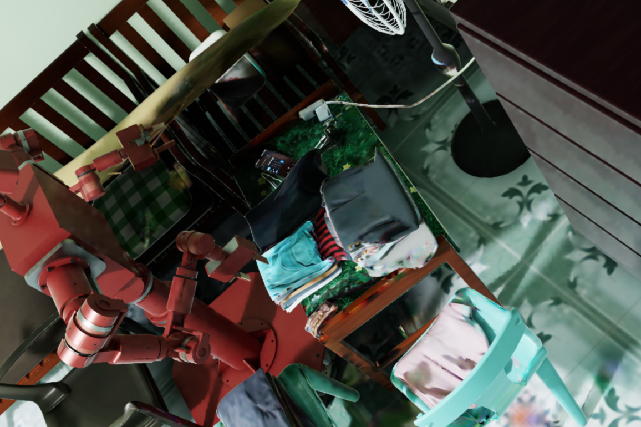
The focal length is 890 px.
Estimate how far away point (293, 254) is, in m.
2.760
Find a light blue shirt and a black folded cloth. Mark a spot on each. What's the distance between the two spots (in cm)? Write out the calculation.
Light blue shirt: pixel (291, 260), depth ≈ 275.3 cm
Black folded cloth: pixel (306, 193), depth ≈ 286.3 cm
Offset in the image plane ≈ 21.3 cm
Depth offset = 286.3 - 275.3 = 11.0 cm
Straight-line distance = √(offset in the image plane² + depth offset²) = √(21.3² + 11.0²) = 24.0 cm
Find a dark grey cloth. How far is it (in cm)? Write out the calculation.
Location: (356, 229)
Edge pixels: (332, 222), (402, 185)
Apparent span = √((402 - 332)² + (222 - 185)²) = 79 px
Real span ≈ 23.8 cm
Distance = focal length · real span / apparent span = 890 · 23.8 / 79 = 268.1 cm
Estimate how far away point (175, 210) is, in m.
3.226
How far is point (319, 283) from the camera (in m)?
2.734
